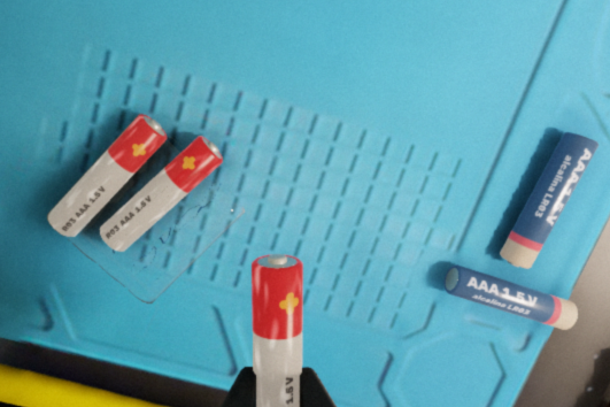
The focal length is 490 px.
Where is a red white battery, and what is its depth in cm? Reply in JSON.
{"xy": [273, 332], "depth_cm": 9.5}
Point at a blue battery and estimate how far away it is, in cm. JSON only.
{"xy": [557, 186], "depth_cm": 14.6}
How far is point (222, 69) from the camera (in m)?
0.14
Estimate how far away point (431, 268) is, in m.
0.16
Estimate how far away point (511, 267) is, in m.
0.16
